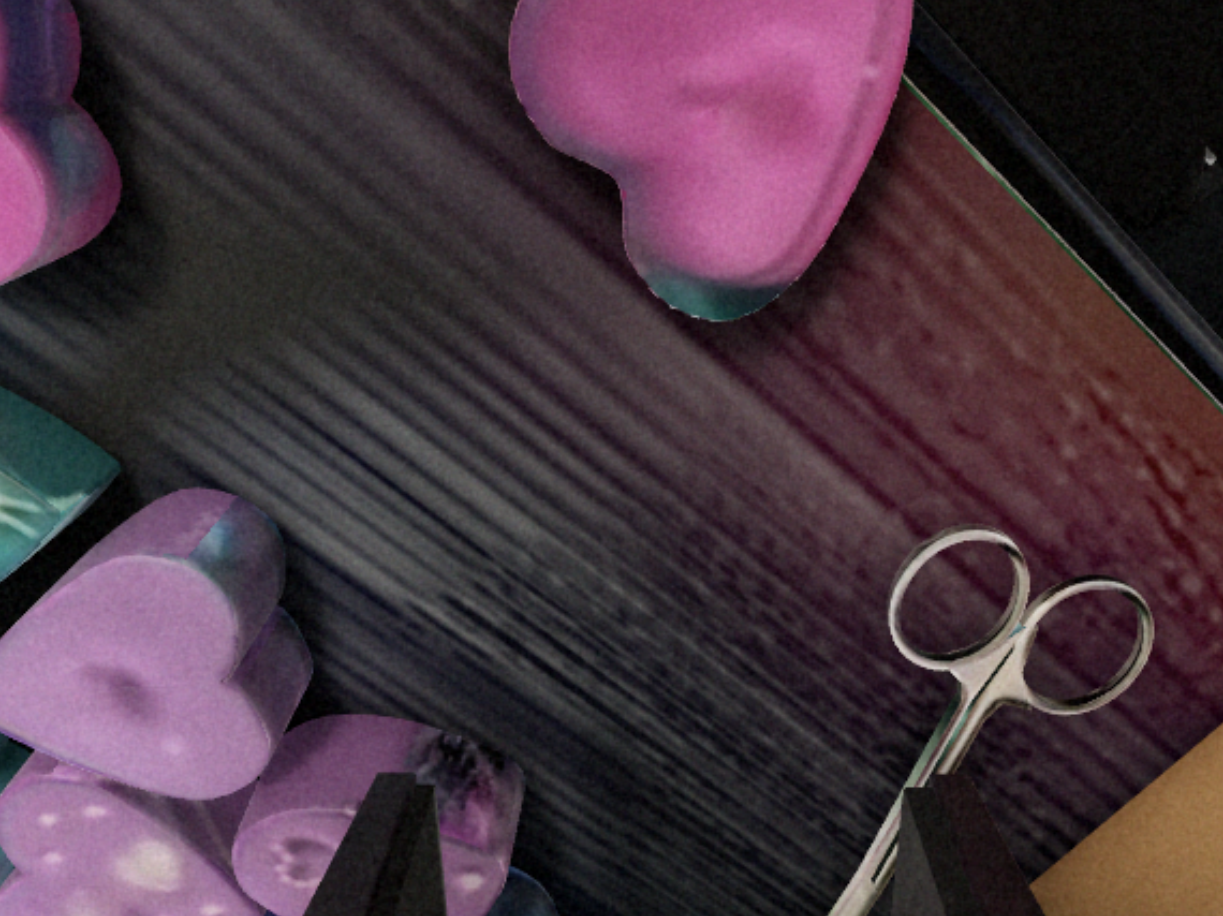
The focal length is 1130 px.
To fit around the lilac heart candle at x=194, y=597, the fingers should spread 0.04 m.
